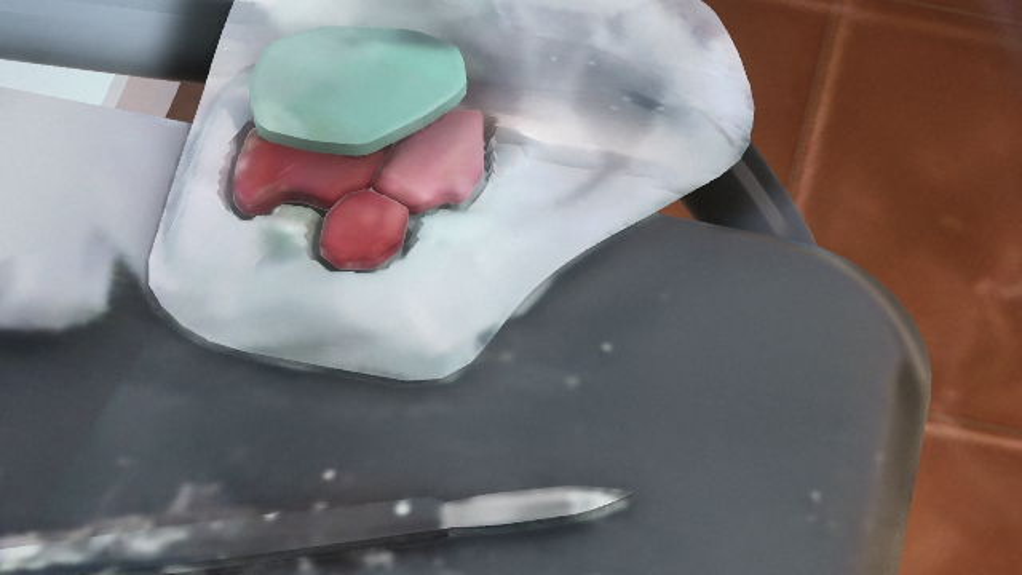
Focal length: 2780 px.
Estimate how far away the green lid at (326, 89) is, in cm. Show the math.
Real size: about 5.9 cm
Endpoints: (249, 86), (462, 96)
Size in pixels = sqrt((462 - 249)^2 + (96 - 86)^2) = 213 px
Depth = focal length * real size / size in pixels = 2780 * 5.9 / 213 = 77.0 cm
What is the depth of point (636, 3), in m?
0.778
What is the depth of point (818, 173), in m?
1.994
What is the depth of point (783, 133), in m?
2.018
